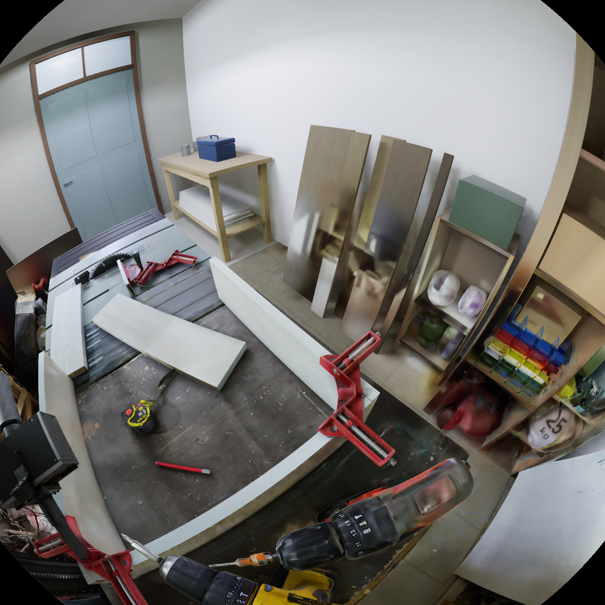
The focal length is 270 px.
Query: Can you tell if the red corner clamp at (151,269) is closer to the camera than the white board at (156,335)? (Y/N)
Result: N
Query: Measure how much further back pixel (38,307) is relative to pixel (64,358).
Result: 0.538 m
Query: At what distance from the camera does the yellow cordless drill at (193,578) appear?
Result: 0.125 m
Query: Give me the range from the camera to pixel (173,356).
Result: 0.520 m
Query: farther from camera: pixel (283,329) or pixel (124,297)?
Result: Pixel (124,297)
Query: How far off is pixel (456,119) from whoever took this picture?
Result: 0.906 m
